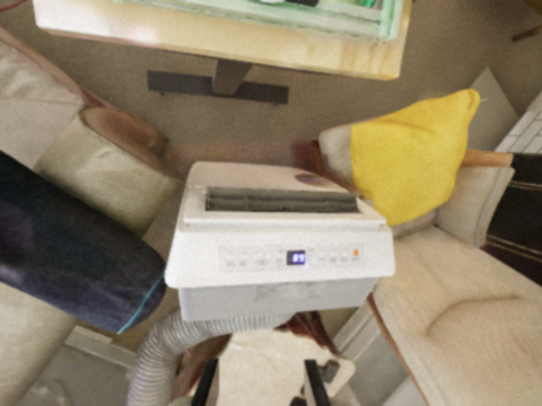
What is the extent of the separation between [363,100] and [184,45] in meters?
1.155

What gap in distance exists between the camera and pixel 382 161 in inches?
30.40

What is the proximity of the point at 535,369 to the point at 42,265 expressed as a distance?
109.3 cm

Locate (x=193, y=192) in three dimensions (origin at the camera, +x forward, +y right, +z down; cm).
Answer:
(53.5, -17.6, -2.3)

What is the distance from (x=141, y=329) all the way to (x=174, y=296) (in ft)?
0.874

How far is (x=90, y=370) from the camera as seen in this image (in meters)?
1.132

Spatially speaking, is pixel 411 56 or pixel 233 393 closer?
pixel 233 393

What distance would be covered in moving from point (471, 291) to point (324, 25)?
3.069 ft

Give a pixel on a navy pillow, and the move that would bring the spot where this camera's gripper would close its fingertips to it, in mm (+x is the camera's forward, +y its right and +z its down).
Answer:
(52, 246), offset (209, -331, -37)

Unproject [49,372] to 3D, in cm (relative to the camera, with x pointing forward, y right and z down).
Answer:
(101.5, -97.1, 74.3)

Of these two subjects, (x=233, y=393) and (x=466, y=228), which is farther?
(x=466, y=228)

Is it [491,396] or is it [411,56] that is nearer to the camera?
[491,396]

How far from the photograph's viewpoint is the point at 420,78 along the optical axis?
1.369 m

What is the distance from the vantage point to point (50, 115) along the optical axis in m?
0.613

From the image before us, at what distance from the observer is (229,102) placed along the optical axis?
1.145 meters

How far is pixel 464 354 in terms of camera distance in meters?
0.654

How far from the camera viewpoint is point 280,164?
128.4 centimetres

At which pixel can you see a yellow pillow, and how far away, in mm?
[400,177], 798 mm

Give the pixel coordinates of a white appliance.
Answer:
[324, 245]

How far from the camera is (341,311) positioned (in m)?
1.648
